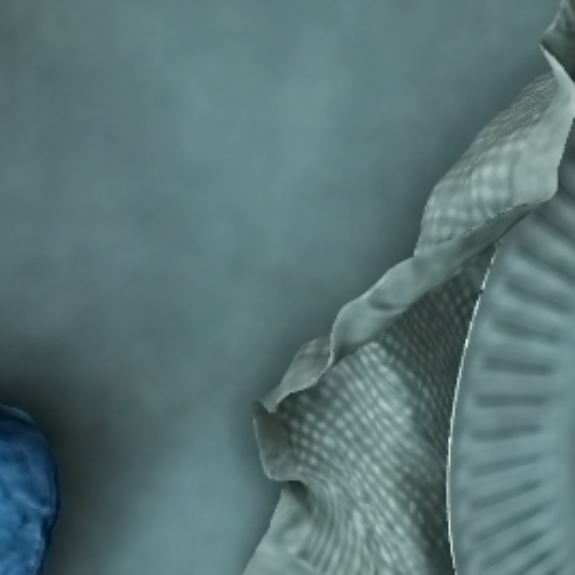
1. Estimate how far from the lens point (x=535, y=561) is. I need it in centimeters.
29.1
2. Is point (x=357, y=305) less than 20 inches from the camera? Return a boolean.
True
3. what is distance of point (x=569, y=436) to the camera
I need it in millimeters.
283
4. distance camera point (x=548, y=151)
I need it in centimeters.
24.3
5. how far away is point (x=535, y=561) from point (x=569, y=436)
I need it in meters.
0.037
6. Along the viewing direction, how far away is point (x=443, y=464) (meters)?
0.300
